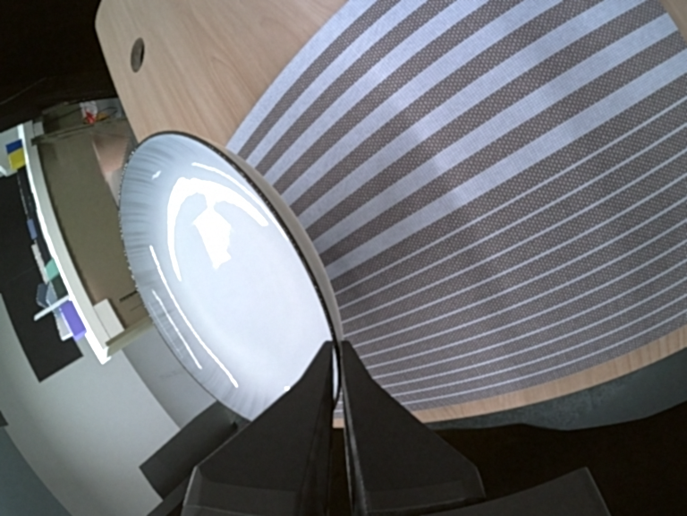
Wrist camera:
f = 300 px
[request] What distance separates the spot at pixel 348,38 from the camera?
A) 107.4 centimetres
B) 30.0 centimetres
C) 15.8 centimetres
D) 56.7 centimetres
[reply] C) 15.8 centimetres
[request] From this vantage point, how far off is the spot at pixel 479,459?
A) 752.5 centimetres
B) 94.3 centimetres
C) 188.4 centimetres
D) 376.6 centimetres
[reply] B) 94.3 centimetres
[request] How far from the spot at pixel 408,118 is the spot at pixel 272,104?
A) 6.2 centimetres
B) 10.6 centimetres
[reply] B) 10.6 centimetres
